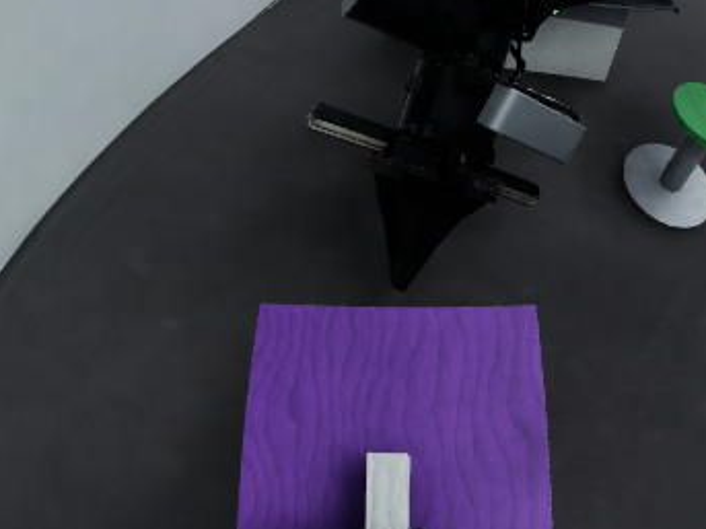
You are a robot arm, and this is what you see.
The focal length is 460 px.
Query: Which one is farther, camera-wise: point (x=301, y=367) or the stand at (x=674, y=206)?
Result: The stand at (x=674, y=206).
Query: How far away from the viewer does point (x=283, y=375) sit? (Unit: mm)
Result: 166 mm.
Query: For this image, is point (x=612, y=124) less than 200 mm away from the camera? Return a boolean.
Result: False
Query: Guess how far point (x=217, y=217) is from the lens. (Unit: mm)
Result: 391 mm.
